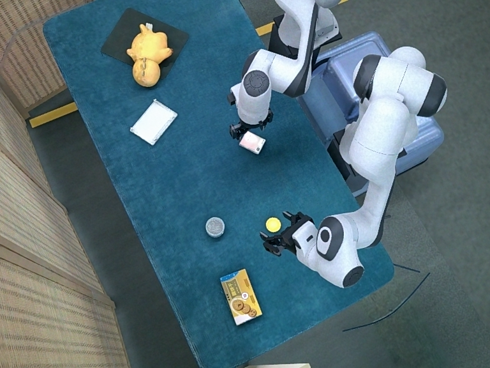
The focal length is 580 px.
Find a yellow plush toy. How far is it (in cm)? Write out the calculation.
Pixel: (147, 50)
Opposite edges: (134, 79), (159, 32)
Apparent size = √((159 − 134)² + (79 − 32)²) = 53 px
Physical size ≈ 19.3 cm
Depth = focal length × physical size / apparent size = 580 × 19.3 / 53 = 211.2 cm
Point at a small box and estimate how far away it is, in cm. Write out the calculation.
Pixel: (252, 145)
Opposite edges: (243, 138), (262, 147)
Apparent size = √((262 − 243)² + (147 − 138)²) = 21 px
Physical size ≈ 7.3 cm
Depth = focal length × physical size / apparent size = 580 × 7.3 / 21 = 201.6 cm
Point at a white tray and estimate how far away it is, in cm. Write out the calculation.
Pixel: (148, 127)
Opposite edges: (141, 137), (166, 106)
Apparent size = √((166 − 141)² + (137 − 106)²) = 40 px
Physical size ≈ 14.4 cm
Depth = focal length × physical size / apparent size = 580 × 14.4 / 40 = 208.8 cm
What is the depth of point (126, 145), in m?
1.97
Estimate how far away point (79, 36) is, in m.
2.09
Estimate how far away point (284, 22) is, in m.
2.06
